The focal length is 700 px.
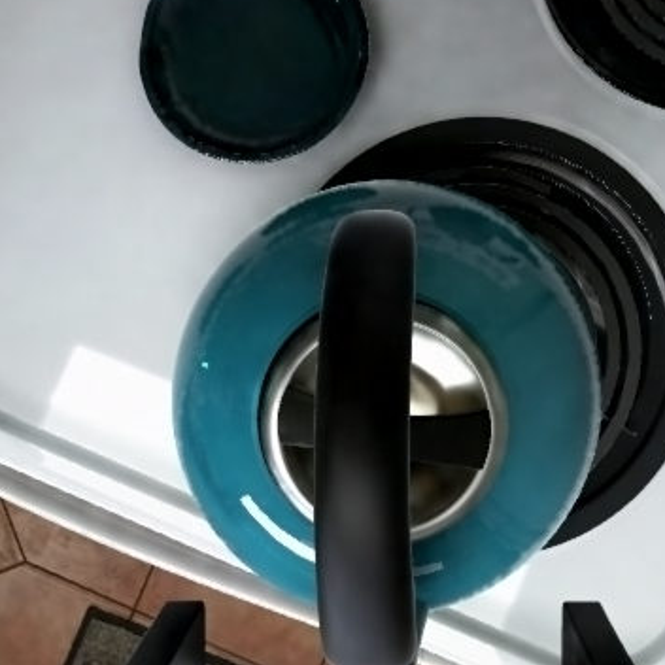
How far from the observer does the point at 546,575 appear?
1.335 ft

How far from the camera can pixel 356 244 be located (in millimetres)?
224

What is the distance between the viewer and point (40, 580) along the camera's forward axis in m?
1.413

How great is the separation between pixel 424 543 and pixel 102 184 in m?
0.262

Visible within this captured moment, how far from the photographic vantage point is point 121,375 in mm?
416

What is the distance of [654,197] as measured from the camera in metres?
0.372

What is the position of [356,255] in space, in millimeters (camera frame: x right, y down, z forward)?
(8, -25, 220)

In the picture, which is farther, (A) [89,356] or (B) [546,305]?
(A) [89,356]

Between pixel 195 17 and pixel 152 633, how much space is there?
1.107 ft

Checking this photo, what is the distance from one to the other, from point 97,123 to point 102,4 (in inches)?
2.67

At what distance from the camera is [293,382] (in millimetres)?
278

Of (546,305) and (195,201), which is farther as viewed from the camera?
(195,201)

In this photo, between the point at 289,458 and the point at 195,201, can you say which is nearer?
the point at 289,458

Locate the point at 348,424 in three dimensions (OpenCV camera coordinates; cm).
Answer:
(0.5, 2.4, 20.0)

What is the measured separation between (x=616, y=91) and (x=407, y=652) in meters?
0.302

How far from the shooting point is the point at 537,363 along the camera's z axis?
0.277 metres

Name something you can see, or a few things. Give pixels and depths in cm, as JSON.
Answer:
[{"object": "teal stove top kettle", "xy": [354, 289], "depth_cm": 21.3}, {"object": "dark small dish", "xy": [218, 85], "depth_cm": 38.3}]

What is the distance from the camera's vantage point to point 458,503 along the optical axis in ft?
0.898
